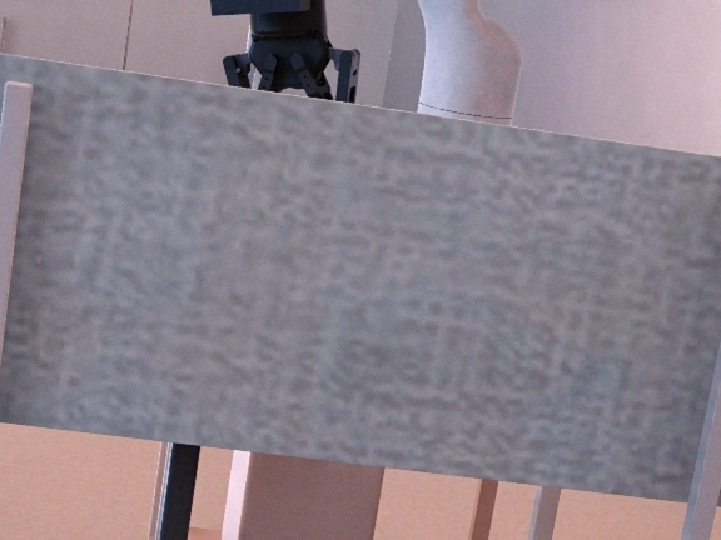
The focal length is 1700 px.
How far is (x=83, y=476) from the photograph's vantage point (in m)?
3.106

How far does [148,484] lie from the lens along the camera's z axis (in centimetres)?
312.0

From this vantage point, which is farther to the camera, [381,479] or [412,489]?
[412,489]

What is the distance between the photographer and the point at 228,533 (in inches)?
90.33

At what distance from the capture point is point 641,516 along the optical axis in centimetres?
338.1

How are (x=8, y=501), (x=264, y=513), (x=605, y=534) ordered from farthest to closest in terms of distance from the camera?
(x=605, y=534) > (x=8, y=501) > (x=264, y=513)

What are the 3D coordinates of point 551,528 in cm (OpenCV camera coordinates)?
(23.8, 32.3, 212.1)

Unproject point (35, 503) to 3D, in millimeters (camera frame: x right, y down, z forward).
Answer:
(-563, 405, 2939)

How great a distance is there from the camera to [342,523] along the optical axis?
6.979 ft

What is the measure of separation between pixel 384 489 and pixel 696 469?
188.7 centimetres

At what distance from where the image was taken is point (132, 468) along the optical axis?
3194mm

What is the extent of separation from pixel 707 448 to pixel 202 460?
6.484 feet

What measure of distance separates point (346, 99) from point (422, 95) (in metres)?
0.339

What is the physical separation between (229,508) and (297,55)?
2.932 ft

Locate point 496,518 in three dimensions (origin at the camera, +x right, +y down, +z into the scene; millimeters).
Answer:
(259, 474, 3238)

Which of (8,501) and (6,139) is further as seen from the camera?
(8,501)

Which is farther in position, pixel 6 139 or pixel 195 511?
pixel 195 511

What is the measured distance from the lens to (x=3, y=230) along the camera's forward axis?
1332 millimetres

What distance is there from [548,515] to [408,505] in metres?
1.131

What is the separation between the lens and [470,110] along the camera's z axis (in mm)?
1915

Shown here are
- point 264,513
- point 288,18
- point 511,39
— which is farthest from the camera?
point 264,513

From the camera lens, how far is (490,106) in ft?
6.295

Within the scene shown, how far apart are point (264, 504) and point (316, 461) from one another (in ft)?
0.275
